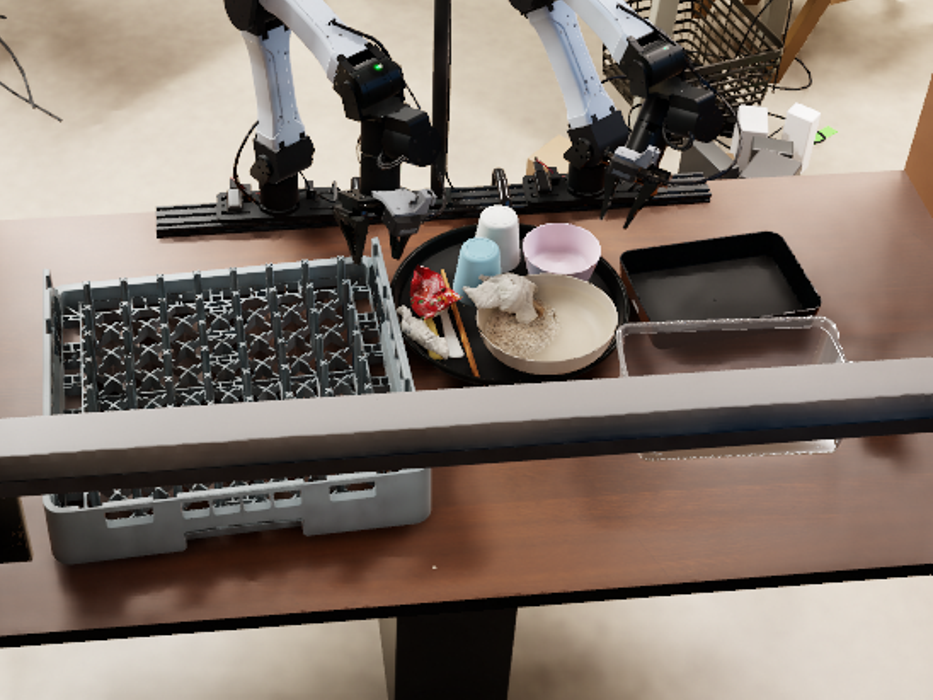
**Question:** width check, the red snack wrapper @ x=436, y=295 vs 0.1 metres: is it wider
**Answer:** No

**Question:** Work out how long the pink bowl @ x=560, y=244 is. I need it in metres.
**Answer:** 0.12

**Question:** Quick one: is the pink bowl @ x=560, y=244 under 0.17 metres wide?
**Answer:** Yes

**Question:** The red snack wrapper @ x=436, y=295 and the cream bowl @ x=596, y=329: distance? I need it in metres.
**Answer:** 0.24

